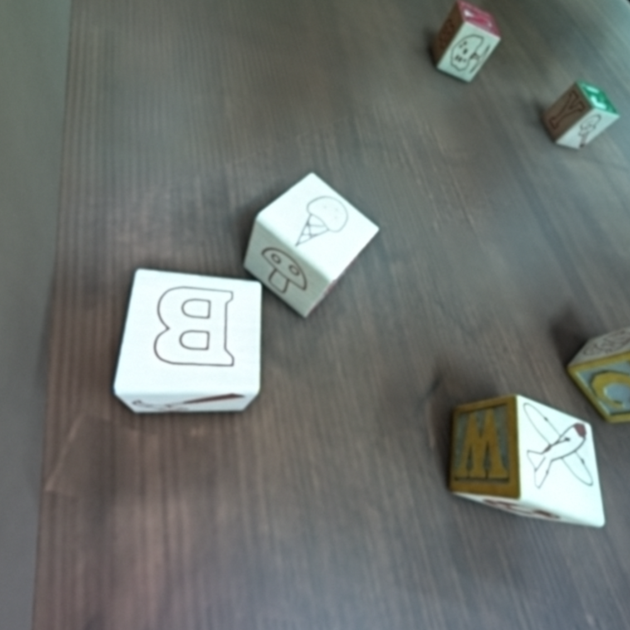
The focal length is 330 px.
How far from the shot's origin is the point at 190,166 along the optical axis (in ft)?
0.44

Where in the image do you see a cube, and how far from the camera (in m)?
(473,26), 0.211 m

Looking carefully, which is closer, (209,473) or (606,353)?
(209,473)

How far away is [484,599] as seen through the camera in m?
0.10

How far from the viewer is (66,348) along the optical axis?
9.5cm

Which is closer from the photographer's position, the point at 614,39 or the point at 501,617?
the point at 501,617

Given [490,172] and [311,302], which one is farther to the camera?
[490,172]

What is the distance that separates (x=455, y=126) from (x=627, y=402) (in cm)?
18.0

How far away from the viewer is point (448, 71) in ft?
0.77

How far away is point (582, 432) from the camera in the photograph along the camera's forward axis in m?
0.10

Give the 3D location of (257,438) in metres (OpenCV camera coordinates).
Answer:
(-0.018, 0.037, 0.102)

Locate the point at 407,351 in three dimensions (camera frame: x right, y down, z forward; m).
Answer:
(0.037, 0.015, 0.131)

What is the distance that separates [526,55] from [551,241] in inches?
9.20

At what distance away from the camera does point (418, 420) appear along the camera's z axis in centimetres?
12.1

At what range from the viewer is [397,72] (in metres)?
0.21

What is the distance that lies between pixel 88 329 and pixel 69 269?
0.02 meters

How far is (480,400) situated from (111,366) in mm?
132

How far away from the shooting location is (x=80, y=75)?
133 millimetres
